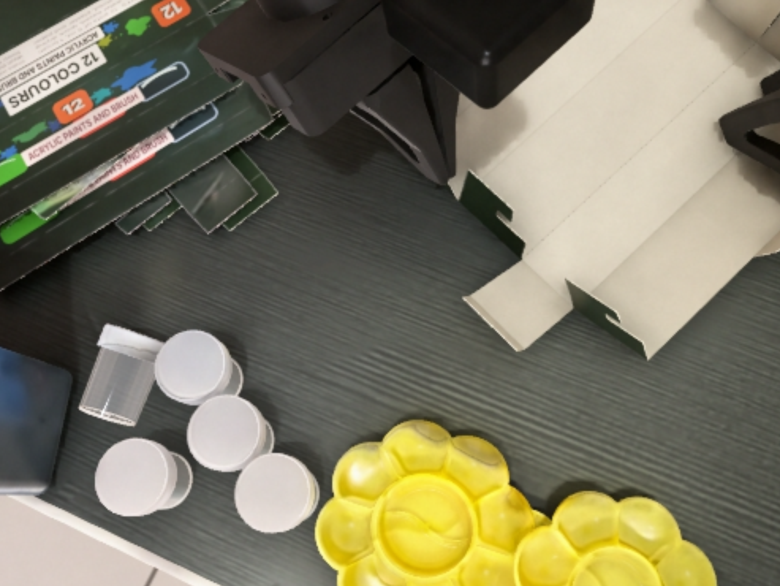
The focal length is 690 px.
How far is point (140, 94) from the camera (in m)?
0.336
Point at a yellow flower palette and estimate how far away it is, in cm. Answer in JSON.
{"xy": [416, 512], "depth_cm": 28.2}
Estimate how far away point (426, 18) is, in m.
0.172
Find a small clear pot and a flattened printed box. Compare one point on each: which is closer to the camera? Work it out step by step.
Small clear pot: pixel (119, 398), depth ≈ 29.0 cm
Flattened printed box: pixel (204, 195), depth ≈ 33.2 cm
Depths: 29.0 < 33.2
Answer: small clear pot
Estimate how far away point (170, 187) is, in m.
0.334
